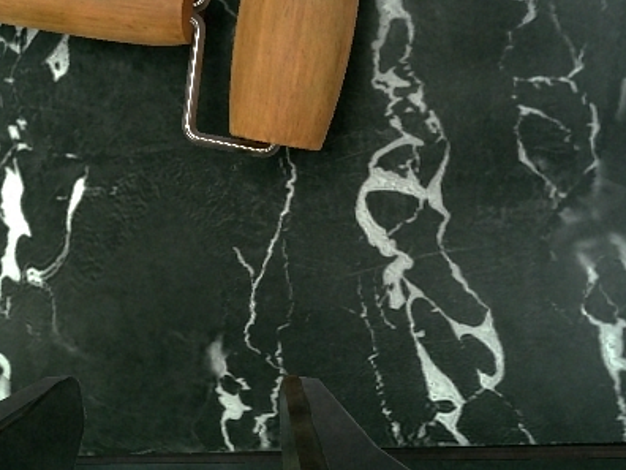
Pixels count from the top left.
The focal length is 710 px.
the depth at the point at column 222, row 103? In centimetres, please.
21.5 cm
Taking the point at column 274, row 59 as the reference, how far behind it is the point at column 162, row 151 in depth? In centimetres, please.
4.4 cm
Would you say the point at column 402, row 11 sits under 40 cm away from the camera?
Yes
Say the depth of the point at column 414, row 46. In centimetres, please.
20.2 cm
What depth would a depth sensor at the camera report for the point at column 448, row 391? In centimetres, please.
21.8 cm
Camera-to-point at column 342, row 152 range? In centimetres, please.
21.1 cm
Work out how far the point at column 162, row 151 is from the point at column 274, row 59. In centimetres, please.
6.1 cm
